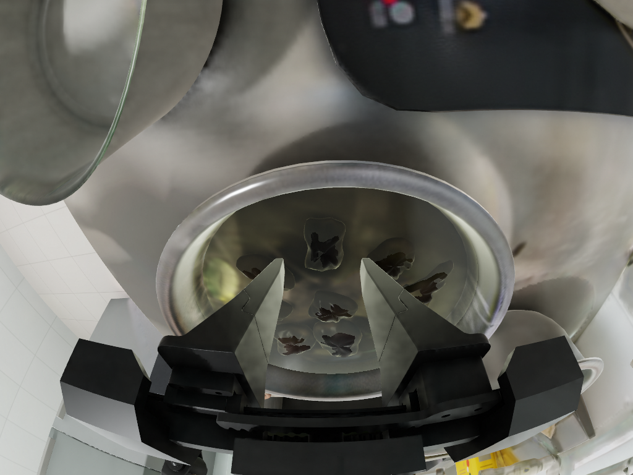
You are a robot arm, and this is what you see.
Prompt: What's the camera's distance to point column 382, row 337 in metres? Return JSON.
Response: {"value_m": 0.116}

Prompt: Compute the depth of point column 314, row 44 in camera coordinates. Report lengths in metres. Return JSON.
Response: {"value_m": 0.129}

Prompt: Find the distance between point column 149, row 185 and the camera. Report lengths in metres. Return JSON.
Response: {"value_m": 0.181}

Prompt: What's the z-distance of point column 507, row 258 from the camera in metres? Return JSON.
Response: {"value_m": 0.132}

